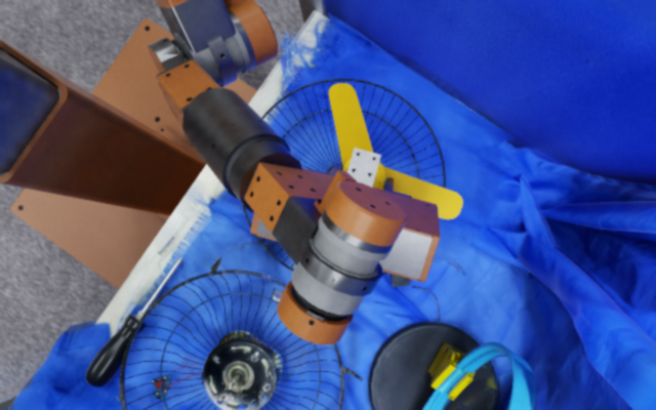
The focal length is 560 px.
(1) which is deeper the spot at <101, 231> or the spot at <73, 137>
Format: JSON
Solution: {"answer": "spot at <101, 231>"}
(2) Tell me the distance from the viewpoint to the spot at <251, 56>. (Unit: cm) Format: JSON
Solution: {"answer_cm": 54.8}
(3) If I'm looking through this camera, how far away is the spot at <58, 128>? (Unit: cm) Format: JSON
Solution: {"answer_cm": 67.8}
